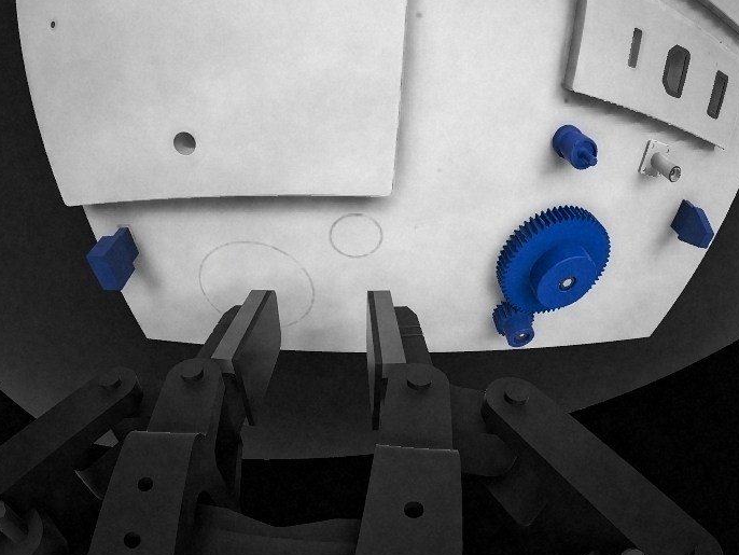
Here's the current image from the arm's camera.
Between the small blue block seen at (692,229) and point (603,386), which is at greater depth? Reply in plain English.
It's point (603,386).

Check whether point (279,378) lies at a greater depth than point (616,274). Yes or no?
Yes.

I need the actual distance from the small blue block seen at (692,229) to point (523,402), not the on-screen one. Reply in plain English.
Roughly 6.7 inches.

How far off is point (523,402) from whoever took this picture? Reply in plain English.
Close to 2.2 inches.

